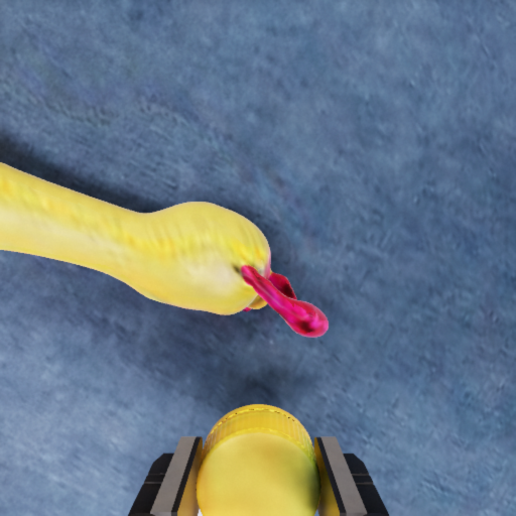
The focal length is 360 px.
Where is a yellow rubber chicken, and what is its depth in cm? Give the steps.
Position in the image: (71, 230)
Edge pixels: (151, 299), (173, 205)
Size in pixels = √((173 - 151)² + (299 - 205)²) = 97 px
Physical size ≈ 3.3 cm
Distance from the camera = focal length · physical size / size in pixels = 360 · 3.3 / 97 = 12.2 cm
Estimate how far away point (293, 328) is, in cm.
12.1
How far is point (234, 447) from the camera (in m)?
0.110
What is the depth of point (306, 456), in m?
0.111
